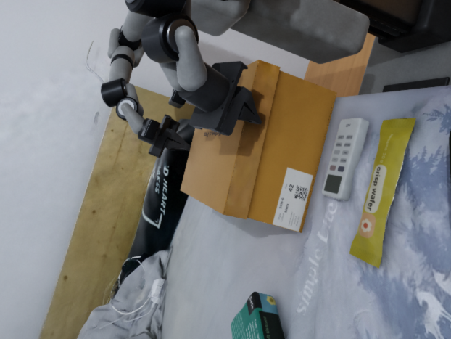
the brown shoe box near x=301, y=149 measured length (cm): 24.5
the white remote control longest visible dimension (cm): 11.9
